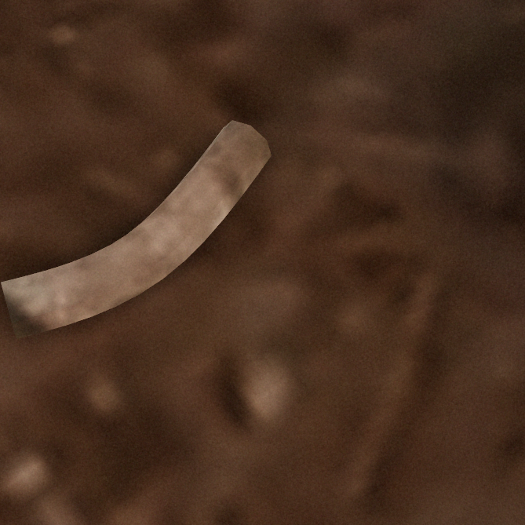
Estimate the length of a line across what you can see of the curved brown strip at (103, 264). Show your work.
Real span ≈ 7.5 cm
Edges: (13, 328), (269, 149)
Apparent span = √((269 − 13)² + (328 − 149)²) = 312 px
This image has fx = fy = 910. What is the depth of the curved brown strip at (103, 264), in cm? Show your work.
Depth = focal length × real span / apparent span = 910 × 7.5 / 312 = 21.9 cm
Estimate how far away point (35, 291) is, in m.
0.20
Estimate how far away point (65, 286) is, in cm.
19.9
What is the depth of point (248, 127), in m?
0.22
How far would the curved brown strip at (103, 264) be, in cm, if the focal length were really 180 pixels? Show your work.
Depth = focal length × real span / apparent span = 180 × 7.5 / 312 = 4.3 cm
